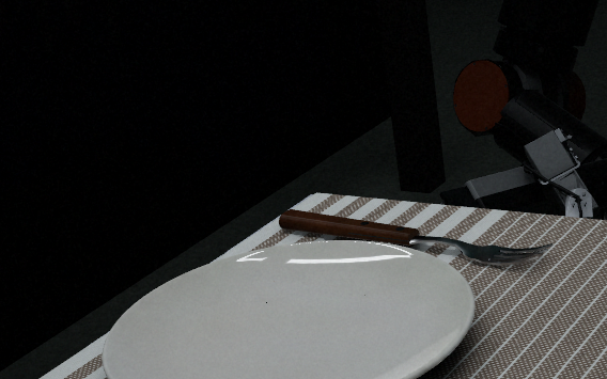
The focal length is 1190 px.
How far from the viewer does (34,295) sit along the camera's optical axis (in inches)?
77.31

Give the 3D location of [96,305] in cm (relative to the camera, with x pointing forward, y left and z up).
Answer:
(208.4, 36.0, -20.3)

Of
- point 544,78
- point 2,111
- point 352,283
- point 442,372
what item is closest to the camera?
point 442,372

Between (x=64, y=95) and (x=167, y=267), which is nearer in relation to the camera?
(x=64, y=95)

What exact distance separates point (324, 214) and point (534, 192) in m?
0.303

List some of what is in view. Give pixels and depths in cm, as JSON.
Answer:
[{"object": "white round plate", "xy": [283, 363], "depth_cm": 63.4}, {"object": "brown handled fork", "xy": [308, 224], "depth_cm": 80.0}]

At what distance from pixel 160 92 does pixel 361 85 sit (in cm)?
68.4

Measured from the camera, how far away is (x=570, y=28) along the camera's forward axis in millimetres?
1363

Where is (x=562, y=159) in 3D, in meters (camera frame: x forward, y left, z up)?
(1.052, -0.229, 0.026)

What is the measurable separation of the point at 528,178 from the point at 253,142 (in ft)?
4.523

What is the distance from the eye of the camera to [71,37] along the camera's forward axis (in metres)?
1.999

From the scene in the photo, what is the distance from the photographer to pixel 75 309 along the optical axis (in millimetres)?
2042

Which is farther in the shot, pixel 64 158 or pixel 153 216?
pixel 153 216

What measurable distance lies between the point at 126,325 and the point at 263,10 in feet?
5.872

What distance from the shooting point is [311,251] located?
734 millimetres

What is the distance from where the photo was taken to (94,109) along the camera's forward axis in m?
2.048

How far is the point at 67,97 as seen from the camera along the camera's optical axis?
6.559 ft

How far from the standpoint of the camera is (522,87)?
137.3cm
